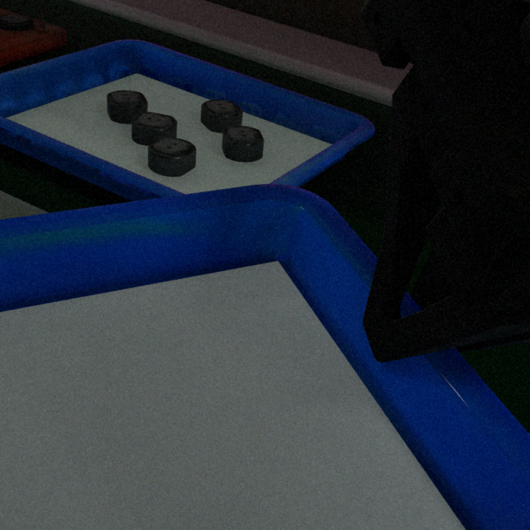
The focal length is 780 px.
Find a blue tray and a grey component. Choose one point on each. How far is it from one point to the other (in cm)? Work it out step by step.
Blue tray: at (9, 101), depth ≈ 50.0 cm
Grey component: at (245, 142), depth ≈ 48.2 cm
Gap across the image ≈ 15.6 cm
Depth gap = 50.0 - 48.2 = 1.8 cm
Distance = √(gap across the image² + depth gap²) = √(15.6² + 1.8²) = 15.7 cm
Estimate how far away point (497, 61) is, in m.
0.146
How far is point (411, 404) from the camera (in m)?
0.215
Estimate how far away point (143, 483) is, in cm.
19.1
